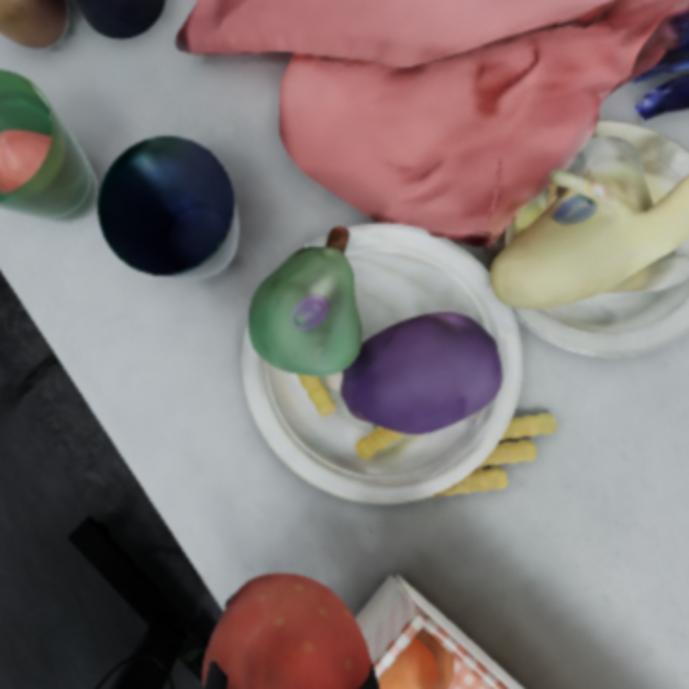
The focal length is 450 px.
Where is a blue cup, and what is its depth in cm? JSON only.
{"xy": [165, 232], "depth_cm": 31.7}
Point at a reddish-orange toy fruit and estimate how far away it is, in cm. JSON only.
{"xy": [322, 655], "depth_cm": 12.4}
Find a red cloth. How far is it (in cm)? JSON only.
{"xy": [456, 0], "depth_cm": 23.1}
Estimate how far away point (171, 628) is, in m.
1.018
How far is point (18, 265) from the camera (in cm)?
33.3
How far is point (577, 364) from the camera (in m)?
0.301
